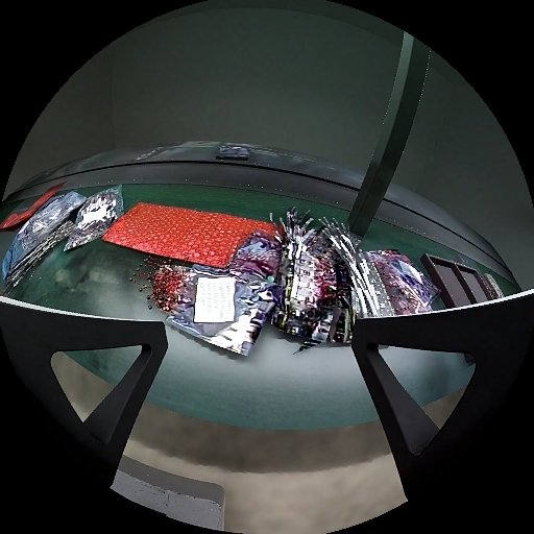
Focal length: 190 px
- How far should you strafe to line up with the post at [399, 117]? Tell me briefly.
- It's 23.2 cm right.
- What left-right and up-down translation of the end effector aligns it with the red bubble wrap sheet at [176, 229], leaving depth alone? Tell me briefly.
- The move is 15.9 cm left and 7.4 cm up.
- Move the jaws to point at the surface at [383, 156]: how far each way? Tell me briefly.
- 21.4 cm right and 21.0 cm up.
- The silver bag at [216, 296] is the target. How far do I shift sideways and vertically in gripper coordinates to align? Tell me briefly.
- You'd move 5.8 cm left and 2.0 cm down.
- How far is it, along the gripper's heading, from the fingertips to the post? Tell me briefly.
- 14.2 cm along the approach axis.
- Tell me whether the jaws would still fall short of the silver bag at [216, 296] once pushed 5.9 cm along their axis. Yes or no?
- yes
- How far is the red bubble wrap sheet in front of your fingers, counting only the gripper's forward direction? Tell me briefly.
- 24.2 cm more.
